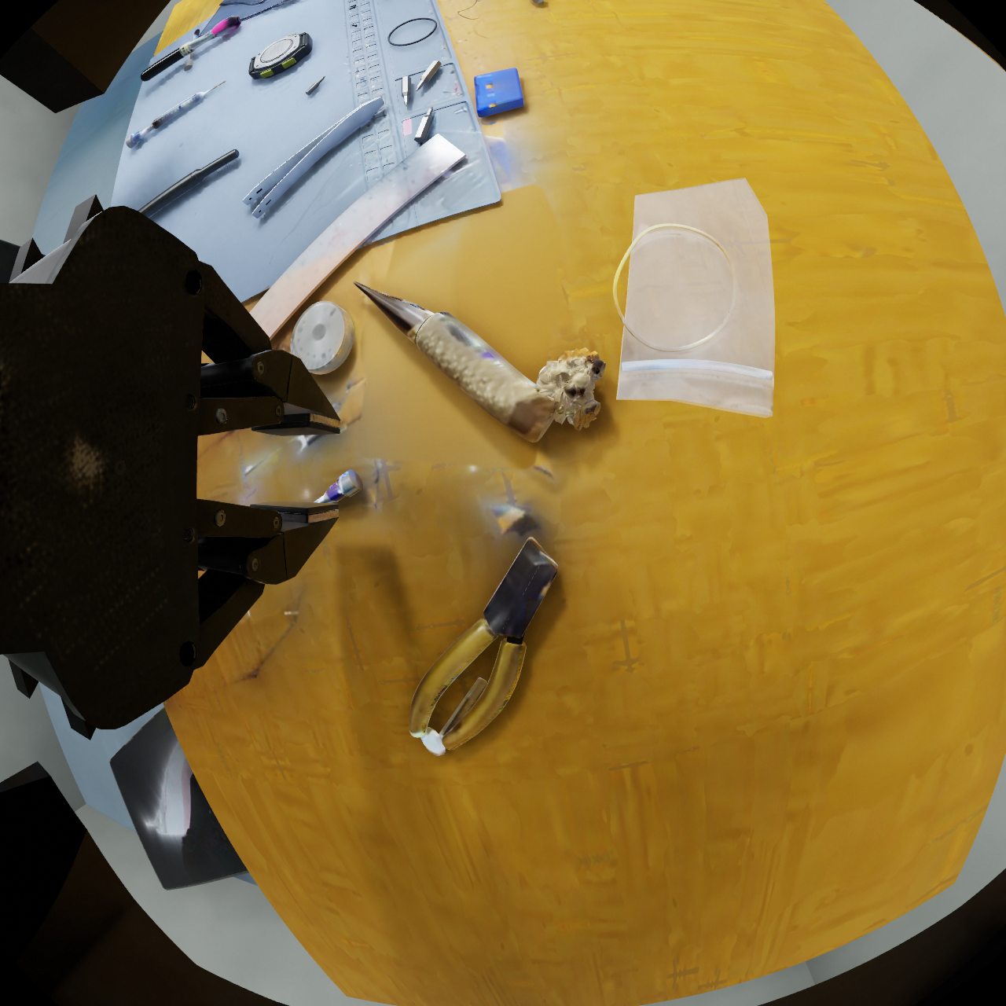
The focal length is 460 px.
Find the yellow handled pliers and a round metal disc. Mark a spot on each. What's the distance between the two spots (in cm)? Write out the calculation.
Yellow handled pliers: at (521, 583), depth ≈ 18.5 cm
Round metal disc: at (323, 328), depth ≈ 19.2 cm
Offset across the image ≈ 14.4 cm
Depth offset = 19.2 − 18.5 = 0.7 cm
Straight-line distance = √(offset across the image² + depth offset²) = √(14.4² + 0.7²) = 14.4 cm
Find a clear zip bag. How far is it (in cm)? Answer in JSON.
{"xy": [706, 233], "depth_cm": 17.4}
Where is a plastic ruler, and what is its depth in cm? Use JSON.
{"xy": [288, 294], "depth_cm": 19.8}
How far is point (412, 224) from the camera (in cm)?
19.1
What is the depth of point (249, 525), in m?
0.108
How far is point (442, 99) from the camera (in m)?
0.185
